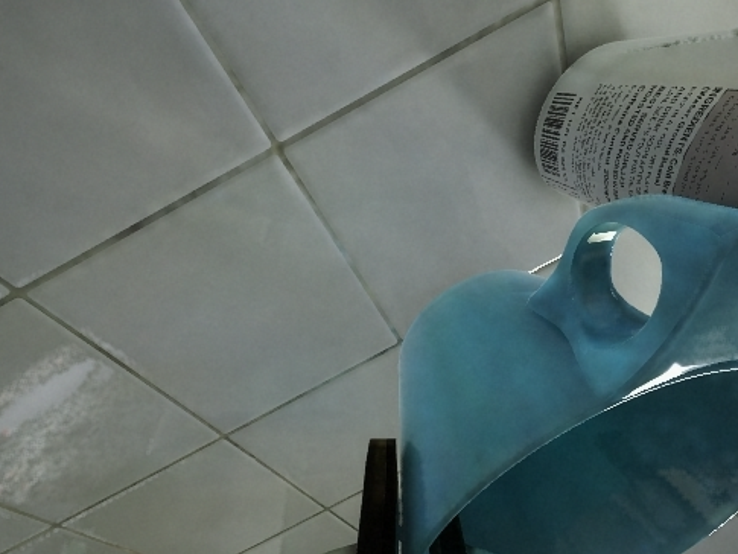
[request] From this vantage point, how far off is the light blue cup at (613, 442)?
[A] 11.2 cm [B] 6.7 cm
[reply] A
[request] From this vantage point, how far off is the point at (528, 245)?
[A] 16.8 cm [B] 8.3 cm [C] 4.1 cm [D] 33.9 cm
[reply] A
[request] From this vantage point, how far off is the point at (403, 280)?
[A] 16.5 cm [B] 35.3 cm
[reply] A
[request] From this vantage point, how far off is the point at (165, 98)?
[A] 11.6 cm [B] 7.9 cm [C] 17.1 cm [D] 25.2 cm
[reply] A
[request] From this vantage point, how far off is the point at (533, 120)?
[A] 9.4 cm [B] 20.2 cm [C] 6.4 cm [D] 13.8 cm
[reply] D
[request] From this vantage point, how far off is the point at (102, 149)?
[A] 7.2 cm [B] 12.1 cm
[reply] B
[request] Camera-to-point at (510, 181) range?
[A] 60.4 cm [B] 14.9 cm [C] 30.0 cm [D] 121.6 cm
[reply] B
[request] Please estimate how far the light blue cup at (613, 442) lies from the point at (510, 181).
[A] 5.4 cm [B] 3.8 cm [C] 10.8 cm [D] 7.6 cm
[reply] C
